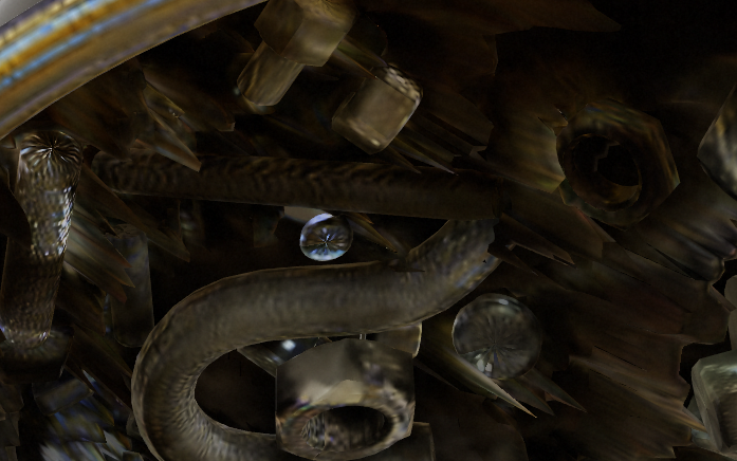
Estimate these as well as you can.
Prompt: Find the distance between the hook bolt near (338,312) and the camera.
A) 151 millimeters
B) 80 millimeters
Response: A

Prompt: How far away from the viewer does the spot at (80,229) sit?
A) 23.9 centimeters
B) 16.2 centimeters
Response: B

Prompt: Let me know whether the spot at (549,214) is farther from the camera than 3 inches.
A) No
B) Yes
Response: B

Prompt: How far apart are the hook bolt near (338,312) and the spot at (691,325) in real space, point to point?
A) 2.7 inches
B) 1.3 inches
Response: B

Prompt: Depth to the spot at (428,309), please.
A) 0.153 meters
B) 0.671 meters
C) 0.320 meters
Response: A

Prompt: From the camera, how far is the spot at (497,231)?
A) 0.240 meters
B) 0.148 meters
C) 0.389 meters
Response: B

